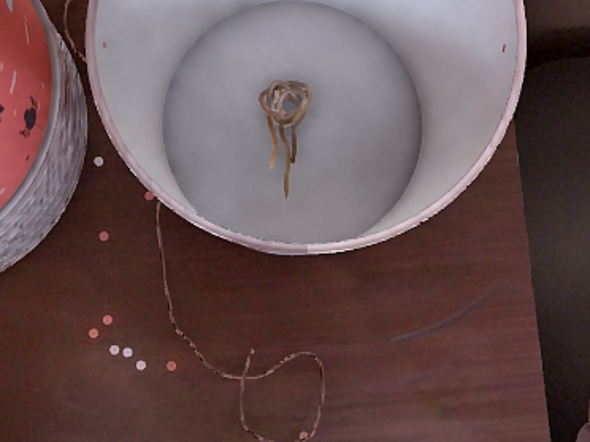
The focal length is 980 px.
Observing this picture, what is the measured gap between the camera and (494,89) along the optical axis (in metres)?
0.40

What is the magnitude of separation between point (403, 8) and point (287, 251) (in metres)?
0.17

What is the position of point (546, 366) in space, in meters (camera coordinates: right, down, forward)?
(0.215, 0.125, 0.842)

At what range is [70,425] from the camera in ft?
1.56

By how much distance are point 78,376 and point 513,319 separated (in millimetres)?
218

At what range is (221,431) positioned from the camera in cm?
47.8

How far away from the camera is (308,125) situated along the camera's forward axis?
1.624 feet

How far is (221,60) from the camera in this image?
0.50 meters

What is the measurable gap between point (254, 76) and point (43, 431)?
20.4 cm

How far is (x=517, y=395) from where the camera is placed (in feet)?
1.60

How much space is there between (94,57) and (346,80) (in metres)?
0.17

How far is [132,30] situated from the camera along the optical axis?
41.9 cm

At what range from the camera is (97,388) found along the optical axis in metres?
0.48

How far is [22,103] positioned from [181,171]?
10.6 centimetres

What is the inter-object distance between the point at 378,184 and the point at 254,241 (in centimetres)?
14.9

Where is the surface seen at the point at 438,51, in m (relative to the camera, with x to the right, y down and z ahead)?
(0.066, -0.078, 0.461)

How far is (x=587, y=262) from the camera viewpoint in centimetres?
86.0

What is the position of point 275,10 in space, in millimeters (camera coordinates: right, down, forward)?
(-10, -107, 505)
